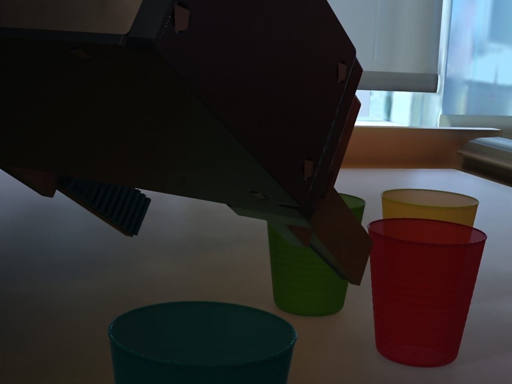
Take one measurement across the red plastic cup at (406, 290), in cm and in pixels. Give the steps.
Physical size ≈ 6.2 cm
Edge pixels: (371, 287), (471, 297)
Size in the image = √((471 − 371)² + (297 − 287)²) = 100 px
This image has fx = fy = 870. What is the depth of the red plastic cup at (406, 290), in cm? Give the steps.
Distance = focal length × physical size / size in the image = 870 × 6.2 / 100 = 53.9 cm
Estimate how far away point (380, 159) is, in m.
1.40
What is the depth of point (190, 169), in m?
0.20
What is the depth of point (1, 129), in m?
0.22
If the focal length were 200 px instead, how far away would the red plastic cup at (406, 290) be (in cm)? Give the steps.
Distance = focal length × physical size / size in the image = 200 × 6.2 / 100 = 12.4 cm
